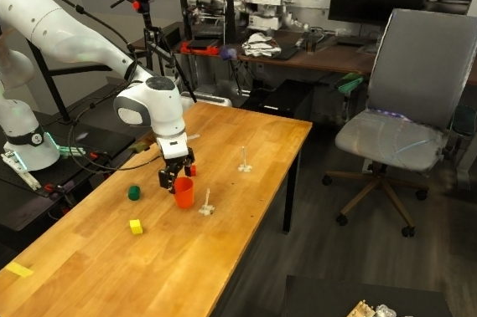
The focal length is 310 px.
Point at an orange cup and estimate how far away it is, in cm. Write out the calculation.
Pixel: (184, 182)
Endpoints: (183, 176), (183, 208)
Apparent size = 208 - 176 = 32 px
Actual size ≈ 10.6 cm
Depth = focal length × actual size / apparent size = 310 × 10.6 / 32 = 102.7 cm
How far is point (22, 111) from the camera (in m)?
1.066
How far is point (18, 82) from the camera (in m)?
1.028
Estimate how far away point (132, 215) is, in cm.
101.4
